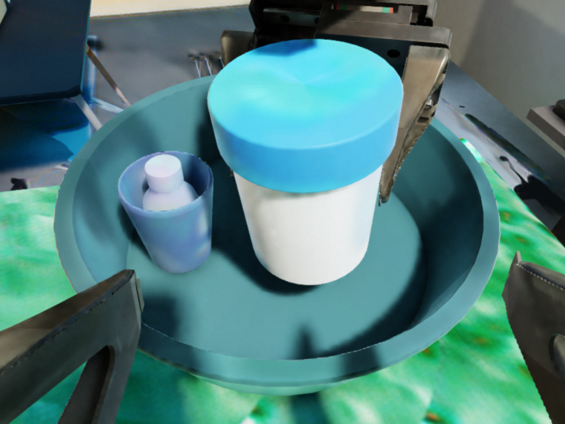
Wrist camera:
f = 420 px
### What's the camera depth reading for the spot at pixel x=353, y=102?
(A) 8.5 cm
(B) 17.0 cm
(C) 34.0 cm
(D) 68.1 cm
B

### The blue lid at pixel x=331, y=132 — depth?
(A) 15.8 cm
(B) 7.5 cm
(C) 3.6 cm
A

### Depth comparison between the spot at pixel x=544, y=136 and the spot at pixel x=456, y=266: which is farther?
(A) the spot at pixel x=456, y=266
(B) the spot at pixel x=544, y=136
B

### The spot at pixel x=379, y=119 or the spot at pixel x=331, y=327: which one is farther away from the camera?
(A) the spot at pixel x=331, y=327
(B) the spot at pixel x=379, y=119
A

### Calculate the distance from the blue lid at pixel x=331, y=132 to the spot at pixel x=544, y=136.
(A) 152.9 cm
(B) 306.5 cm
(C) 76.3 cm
A

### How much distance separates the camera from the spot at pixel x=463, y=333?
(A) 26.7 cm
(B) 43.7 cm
A

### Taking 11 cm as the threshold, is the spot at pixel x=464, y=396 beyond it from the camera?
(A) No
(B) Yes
B

